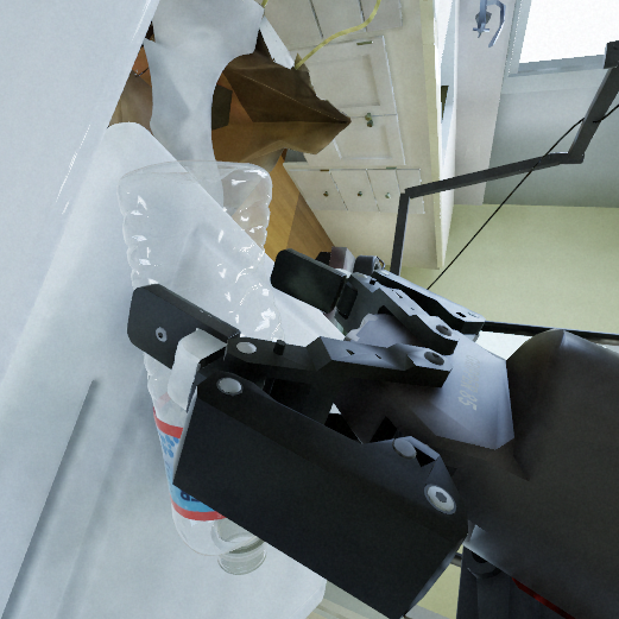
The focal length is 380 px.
The estimated distance from the surface at (283, 261) to the brown paper bag near (245, 130) is 0.481 metres.
The depth offset of the brown paper bag near (245, 130) relative to the surface at (310, 143) is 0.119 metres.
Going straight from the surface at (40, 462) to the surface at (108, 32) covers 0.128 metres.
